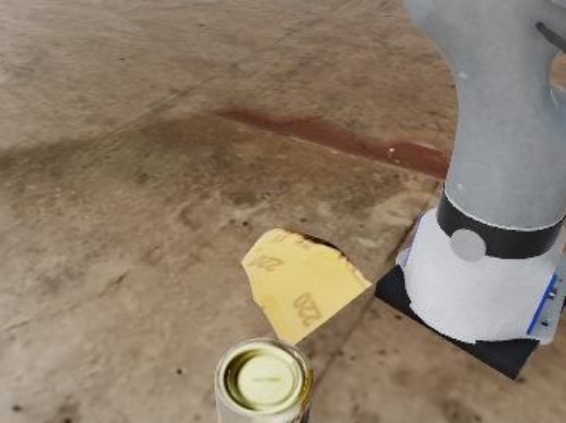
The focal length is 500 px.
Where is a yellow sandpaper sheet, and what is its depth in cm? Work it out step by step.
Position in the image: (292, 272)
Edges: (259, 304), (335, 245)
Apparent span = √((335 − 259)² + (304 − 245)²) = 96 px
Actual span ≈ 10.7 cm
Depth = focal length × actual span ÷ apparent span = 500 × 10.7 ÷ 96 = 55.7 cm
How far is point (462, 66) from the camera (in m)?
0.379
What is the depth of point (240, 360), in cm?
43.9
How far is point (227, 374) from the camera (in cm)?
42.7
